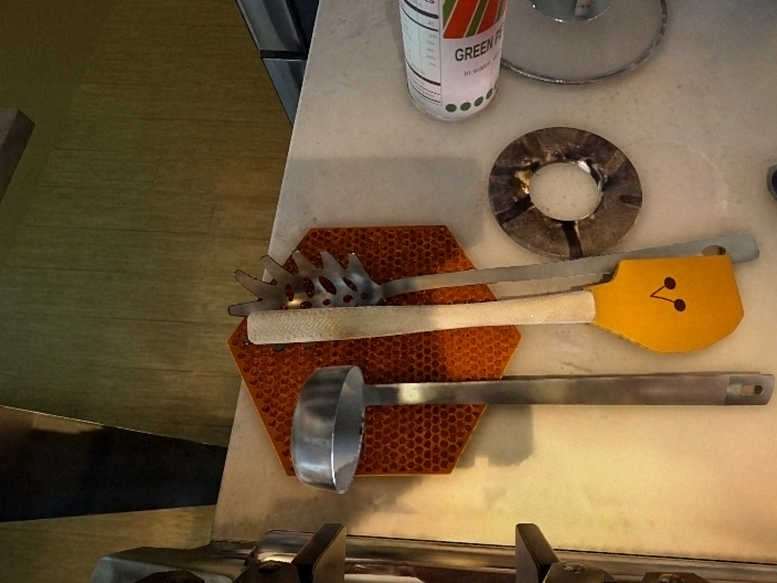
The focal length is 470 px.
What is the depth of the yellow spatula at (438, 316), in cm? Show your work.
Physical size ≈ 31.8 cm
Edges: (247, 326), (741, 301)
Apparent size = √((741 - 247)² + (326 - 301)²) = 495 px
Depth = focal length × physical size / apparent size = 470 × 31.8 / 495 = 30.2 cm
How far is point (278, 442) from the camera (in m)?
0.29
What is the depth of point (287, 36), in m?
0.74
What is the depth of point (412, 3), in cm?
29.5
